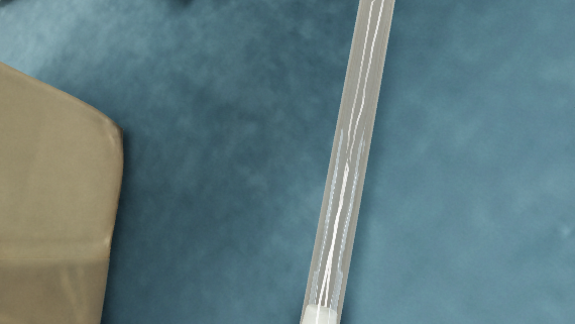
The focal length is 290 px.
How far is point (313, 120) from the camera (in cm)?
16.6
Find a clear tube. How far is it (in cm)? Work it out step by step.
Location: (363, 44)
Edges: (331, 151), (367, 157)
Size in the image = √((367 − 331)² + (157 − 151)²) = 36 px
Actual size ≈ 1.8 cm
Distance from the camera = focal length × actual size / size in the image = 290 × 1.8 / 36 = 14.5 cm
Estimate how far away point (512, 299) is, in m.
0.131
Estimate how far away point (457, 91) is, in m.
0.150
